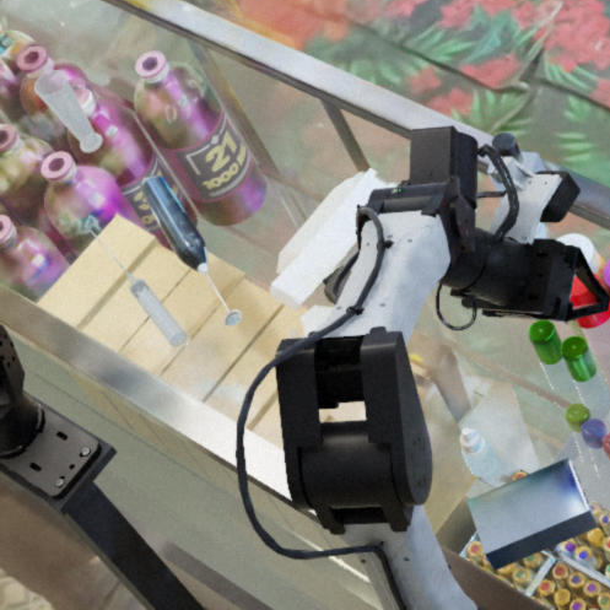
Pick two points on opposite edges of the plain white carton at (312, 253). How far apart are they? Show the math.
Physical size ≈ 17.1 cm
Edge pixels: (275, 299), (377, 175)
Apparent size = √((377 - 275)² + (299 - 175)²) = 161 px
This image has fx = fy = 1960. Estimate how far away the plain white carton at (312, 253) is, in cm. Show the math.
Distance from the camera = focal length × physical size / apparent size = 1960 × 17.1 / 161 = 208.2 cm
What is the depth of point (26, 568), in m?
3.050
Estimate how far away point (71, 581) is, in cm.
301.4
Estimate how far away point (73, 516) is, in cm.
207.1
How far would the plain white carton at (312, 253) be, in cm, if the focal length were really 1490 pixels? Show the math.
Distance from the camera = focal length × physical size / apparent size = 1490 × 17.1 / 161 = 158.3 cm
